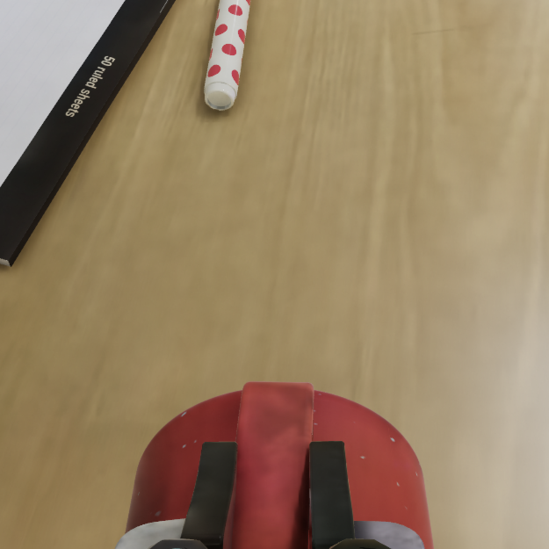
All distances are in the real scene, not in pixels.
Question: Checking: how far is the spot at [54, 487] from the spot at [90, 133]? Roughly is fine.
Answer: 0.18 metres.

Question: Checking: how far is the spot at [67, 122] from the spot at [97, 57]? Roughly is fine.
Answer: 0.05 metres.

Question: Checking: how far is the spot at [303, 478] from the spot at [205, 140]? Roughly is fine.
Answer: 0.28 metres.

Question: Can you tell how far the spot at [303, 478] is from the camera? Roughly is fine.
Answer: 0.17 metres.

Question: depth from camera for the spot at [205, 140]
Roughly is fine.
Answer: 0.43 metres.

Question: How much farther from the camera is the spot at [67, 122] than the spot at [54, 487]? Roughly is fine.
Answer: 0.10 metres.

Question: Let me know the depth of the spot at [90, 133]. Roughly is fine.
Answer: 0.43 metres.

Question: camera to the spot at [350, 427] distance pls
Roughly is fine.
Answer: 0.23 metres.

